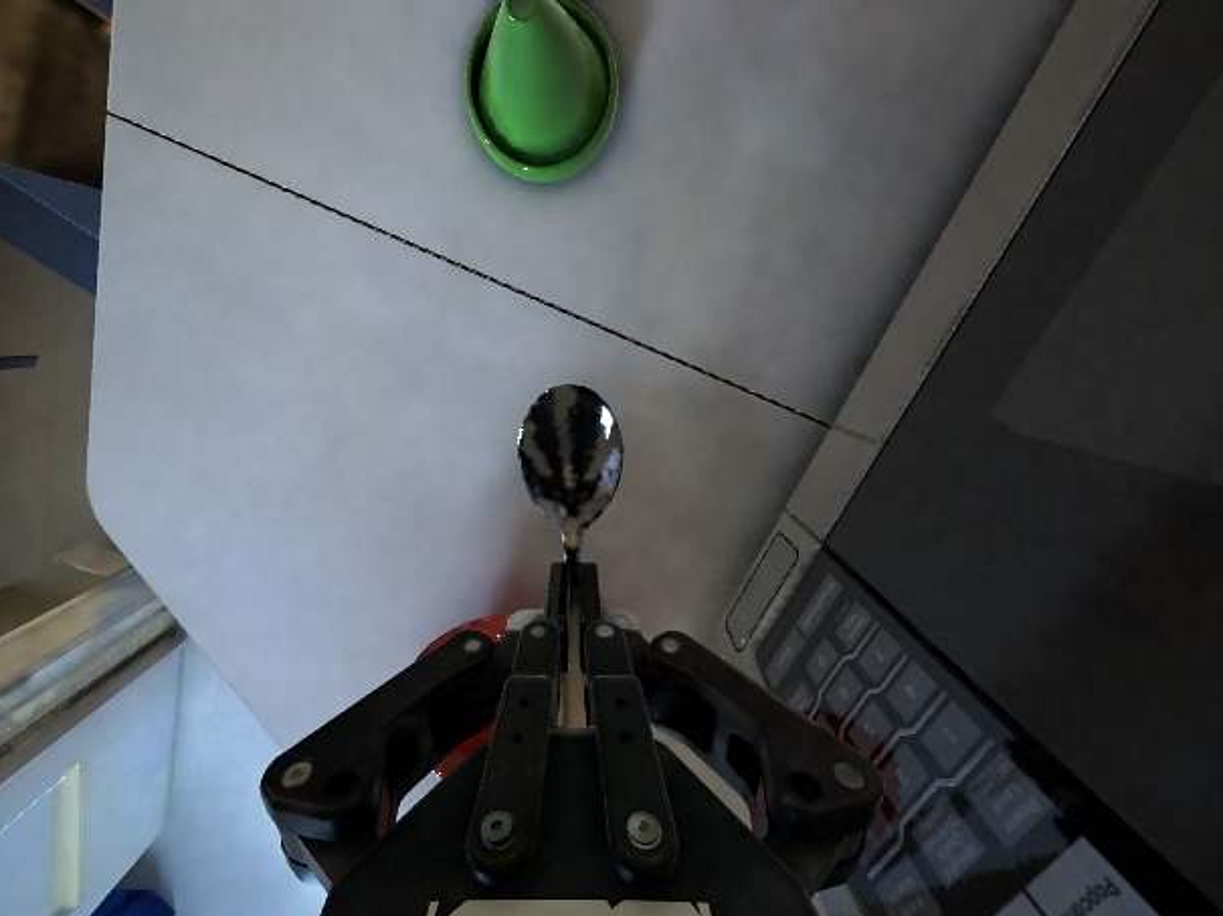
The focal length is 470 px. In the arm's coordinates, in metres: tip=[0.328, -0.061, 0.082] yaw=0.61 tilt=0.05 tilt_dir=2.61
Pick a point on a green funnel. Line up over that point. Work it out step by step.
Green funnel: pixel (552, 57)
Spot straight below the gripper: (577, 490)
Error right in the picture: about -0.008 m
Error up in the picture: about 0.189 m
Picture right, in the arm's axes = (cos(yaw), sin(yaw)) = (cos(0.61), sin(0.61)) = (0.820, 0.573)
Picture up, in the arm's axes = (-sin(yaw), cos(yaw)) = (-0.573, 0.820)
Move = error right * picture right + error up * picture up = -0.008 * (0.820, 0.573) + 0.189 * (-0.573, 0.820) = (-0.115, 0.150) m
Target = tip + move = (0.328, -0.061) + (-0.115, 0.150) = (0.213, 0.089) m
Distance to move = sqrt((-0.115)^2 + 0.150^2) = 0.189 m
Lined up before moving (within 0.02 m)? 0.189 >= 0.02, so no
